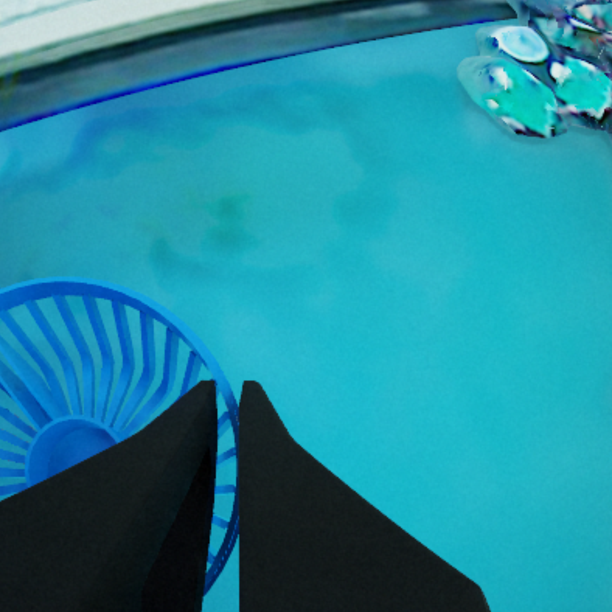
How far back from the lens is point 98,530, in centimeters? 4.6 cm
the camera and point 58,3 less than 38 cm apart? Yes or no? yes
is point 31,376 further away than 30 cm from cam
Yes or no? no
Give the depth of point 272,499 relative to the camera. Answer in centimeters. 5.6 cm
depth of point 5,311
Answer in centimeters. 12.0 cm
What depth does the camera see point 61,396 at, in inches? 5.3 in
